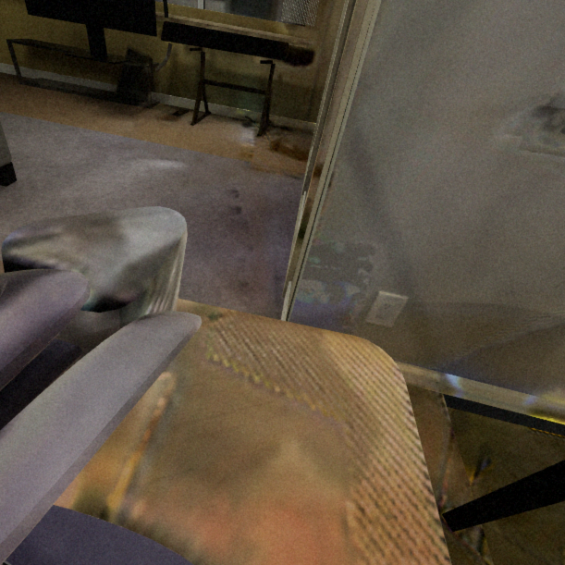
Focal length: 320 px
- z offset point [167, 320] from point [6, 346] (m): 0.029
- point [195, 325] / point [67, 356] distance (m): 0.037
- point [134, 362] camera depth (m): 0.074
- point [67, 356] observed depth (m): 0.084
